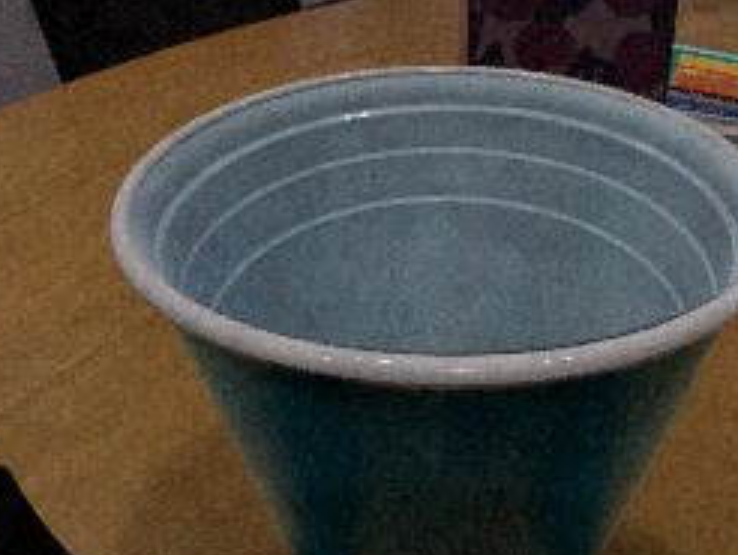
Operator: Find the distance between the teal cup at column 463, row 262 and the camera. In centimetres, please. Tell me briefly.
Robot: About 14.7 cm from the camera.
Operator: Which object lies further away from the lens, point column 106, row 433 or the blue grey booklet at column 685, row 109? Tell me briefly.
Robot: The blue grey booklet at column 685, row 109, it's more distant.
Operator: Can you tell how far point column 103, row 277 is from the camera in centimetres? Tell me briefly.
Robot: That's 29.4 cm.
Operator: What distance separates point column 529, row 424 from the camera in centimetres? Tell me briefly.
Robot: That's 6.3 cm.
Operator: Say the depth of point column 250, row 547. In centimetres, please. Tell me briefly.
Robot: It's about 17.1 cm away.
Operator: How much deeper does point column 238, row 172 sit in the image than point column 382, row 526 in centimetres? Tell me briefly.
Robot: Close to 3.9 cm.
